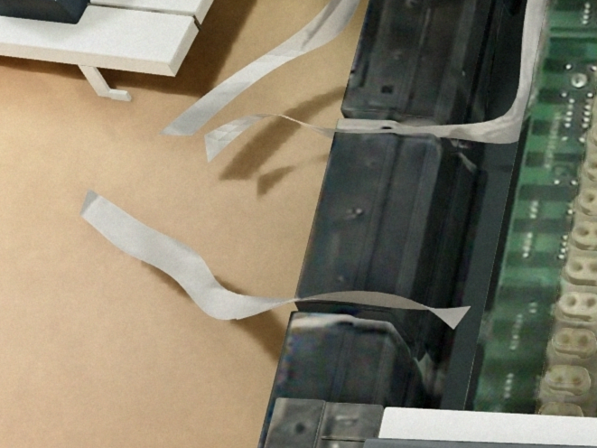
How far back from the lens is the spot at (419, 225)?
A. 129 cm
B. 88 cm
B
How far back from the lens is the spot at (375, 444)?
A. 80 cm
B. 154 cm
A
How far back from the lens is the spot at (547, 394)?
A. 137 cm
B. 82 cm
B
How far back from the lens is the spot at (404, 99)?
A. 45 cm
B. 128 cm
C. 64 cm
D. 90 cm
D
